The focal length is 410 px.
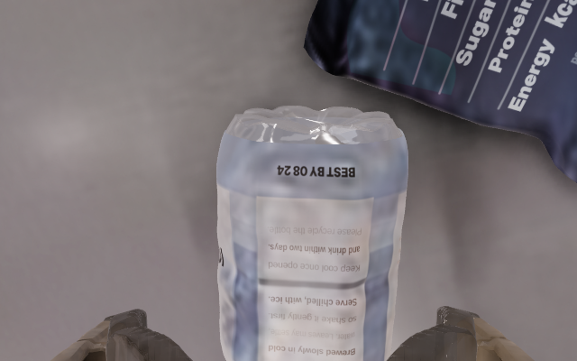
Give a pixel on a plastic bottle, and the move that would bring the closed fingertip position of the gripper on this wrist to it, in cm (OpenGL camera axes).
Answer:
(306, 247), offset (0.4, 4.3, 5.0)

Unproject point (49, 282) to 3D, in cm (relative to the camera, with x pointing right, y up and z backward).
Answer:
(-13.2, -5.6, -22.5)

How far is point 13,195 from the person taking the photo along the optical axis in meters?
0.21

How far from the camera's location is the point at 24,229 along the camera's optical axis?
219 millimetres

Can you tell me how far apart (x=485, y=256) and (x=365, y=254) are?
8.2cm

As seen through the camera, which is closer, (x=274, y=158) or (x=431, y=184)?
(x=274, y=158)

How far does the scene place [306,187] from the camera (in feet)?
0.38

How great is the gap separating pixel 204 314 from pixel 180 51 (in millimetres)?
129

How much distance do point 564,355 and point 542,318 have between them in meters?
0.02

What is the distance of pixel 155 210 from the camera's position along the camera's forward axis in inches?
7.88

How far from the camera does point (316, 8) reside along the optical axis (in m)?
0.14

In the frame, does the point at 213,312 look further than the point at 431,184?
Yes

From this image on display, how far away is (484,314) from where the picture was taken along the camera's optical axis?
0.18 metres

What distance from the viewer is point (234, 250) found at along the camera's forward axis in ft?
0.43

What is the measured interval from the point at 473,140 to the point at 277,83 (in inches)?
3.27

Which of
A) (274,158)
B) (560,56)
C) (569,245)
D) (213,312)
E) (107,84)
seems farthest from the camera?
(213,312)

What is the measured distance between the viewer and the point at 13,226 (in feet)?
0.72

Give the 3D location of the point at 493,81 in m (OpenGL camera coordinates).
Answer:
(0.071, 0.034, -0.141)
